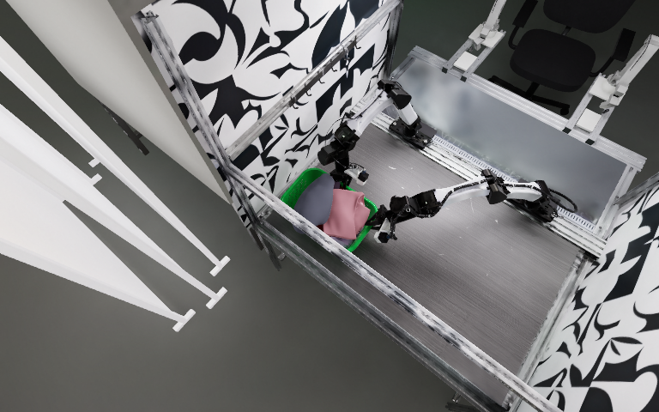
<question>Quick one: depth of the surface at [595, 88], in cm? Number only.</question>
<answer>172</answer>
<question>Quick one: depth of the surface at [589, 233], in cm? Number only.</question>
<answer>146</answer>
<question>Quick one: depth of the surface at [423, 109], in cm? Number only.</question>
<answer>177</answer>
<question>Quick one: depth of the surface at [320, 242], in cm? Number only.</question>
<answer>102</answer>
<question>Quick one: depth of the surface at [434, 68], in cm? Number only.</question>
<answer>189</answer>
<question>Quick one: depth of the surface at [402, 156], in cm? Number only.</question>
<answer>164</answer>
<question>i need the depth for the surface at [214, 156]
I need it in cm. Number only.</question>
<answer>110</answer>
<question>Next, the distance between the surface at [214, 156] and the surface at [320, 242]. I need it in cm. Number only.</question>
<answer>43</answer>
